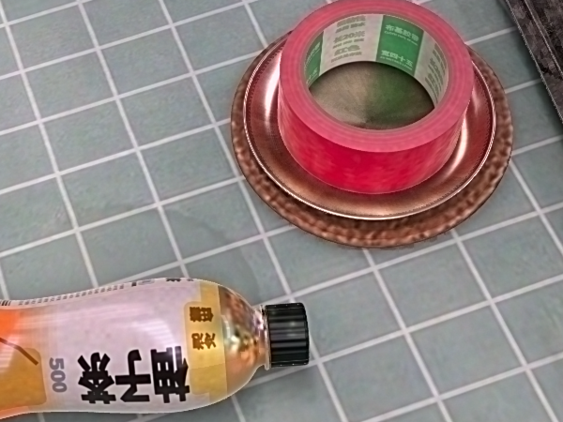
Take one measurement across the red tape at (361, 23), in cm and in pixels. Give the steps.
Actual size ≈ 9.8 cm
Edges: (279, 71), (464, 117)
Apparent size = √((464 - 279)² + (117 - 71)²) = 191 px
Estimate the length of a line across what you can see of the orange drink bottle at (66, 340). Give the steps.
Actual size ≈ 5.6 cm
Edges: (63, 294), (73, 411)
Apparent size = √((73 - 63)² + (411 - 294)²) = 117 px
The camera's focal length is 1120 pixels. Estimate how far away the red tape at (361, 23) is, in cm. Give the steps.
Depth = focal length · actual size / apparent size = 1120 · 9.8 / 191 = 57.5 cm
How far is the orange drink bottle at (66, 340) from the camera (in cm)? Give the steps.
Depth = focal length · actual size / apparent size = 1120 · 5.6 / 117 = 53.6 cm
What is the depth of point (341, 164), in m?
0.590
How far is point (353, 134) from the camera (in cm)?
57.7
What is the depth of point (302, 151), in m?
0.606
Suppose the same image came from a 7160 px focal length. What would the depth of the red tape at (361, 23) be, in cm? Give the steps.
Depth = focal length · actual size / apparent size = 7160 · 9.8 / 191 = 367.4 cm
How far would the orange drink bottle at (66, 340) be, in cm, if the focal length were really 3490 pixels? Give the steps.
Depth = focal length · actual size / apparent size = 3490 · 5.6 / 117 = 167.0 cm
